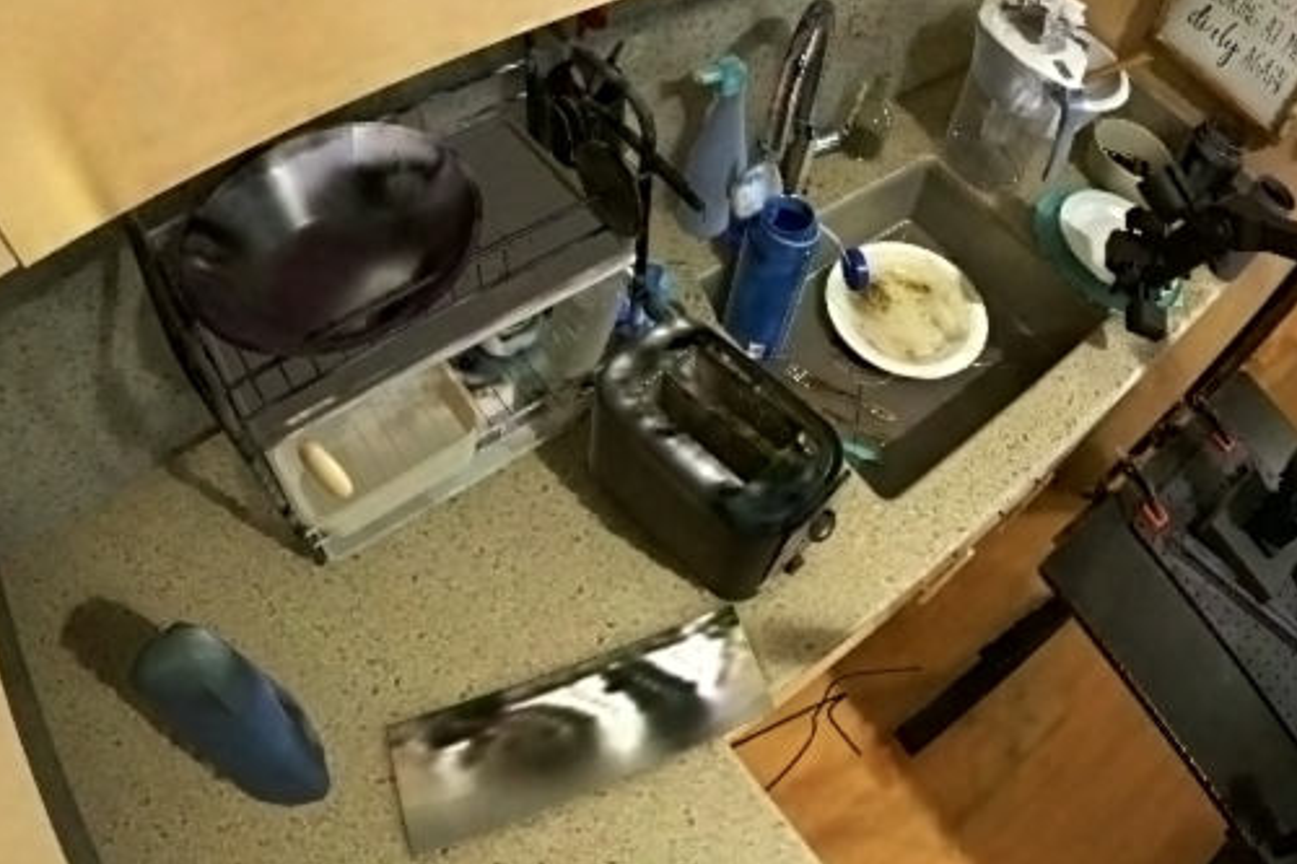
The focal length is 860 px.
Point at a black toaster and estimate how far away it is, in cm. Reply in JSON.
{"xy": [696, 416], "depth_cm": 83.8}
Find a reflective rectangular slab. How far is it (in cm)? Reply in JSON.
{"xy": [642, 712], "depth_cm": 81.9}
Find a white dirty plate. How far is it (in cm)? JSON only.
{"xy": [904, 315], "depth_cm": 131.8}
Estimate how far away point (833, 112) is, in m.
1.307
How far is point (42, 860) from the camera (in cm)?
21.0
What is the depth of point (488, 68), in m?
0.841
